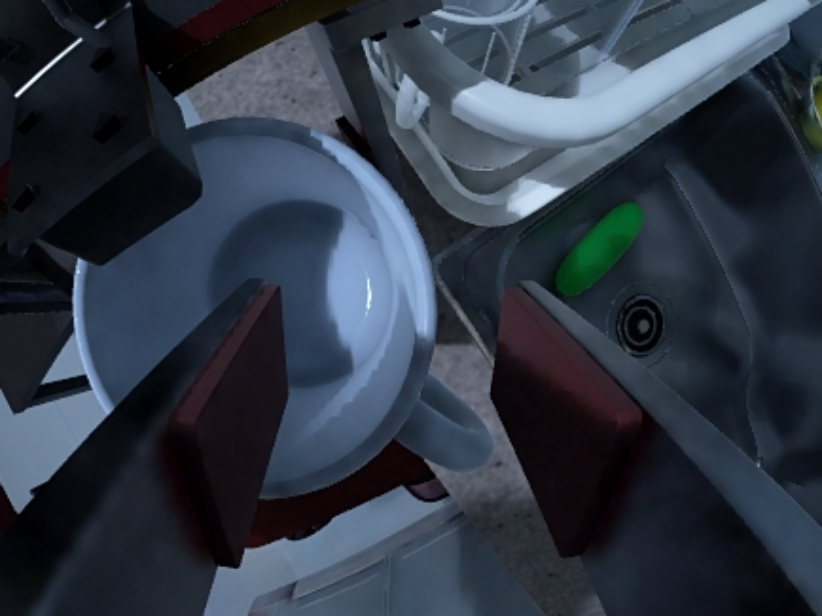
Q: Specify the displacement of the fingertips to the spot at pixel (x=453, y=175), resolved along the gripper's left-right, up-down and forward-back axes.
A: Right: 46 millimeters / up: 21 millimeters / forward: 182 millimeters
